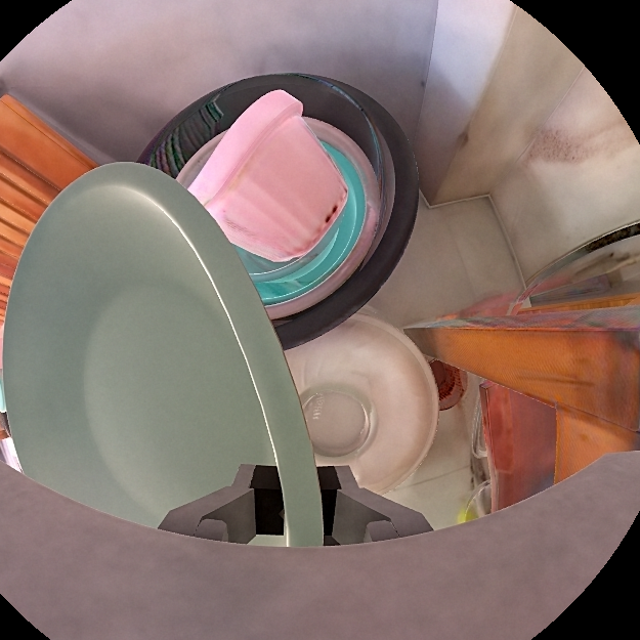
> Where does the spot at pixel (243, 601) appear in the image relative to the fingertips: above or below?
In the image, the spot at pixel (243, 601) is below the fingertips.
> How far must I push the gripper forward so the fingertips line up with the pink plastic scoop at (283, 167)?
4.2 in ahead.
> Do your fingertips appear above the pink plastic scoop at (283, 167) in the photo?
No.
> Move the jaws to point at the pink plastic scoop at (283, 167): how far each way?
0.3 in left and 7.2 in up to line up with the pink plastic scoop at (283, 167).
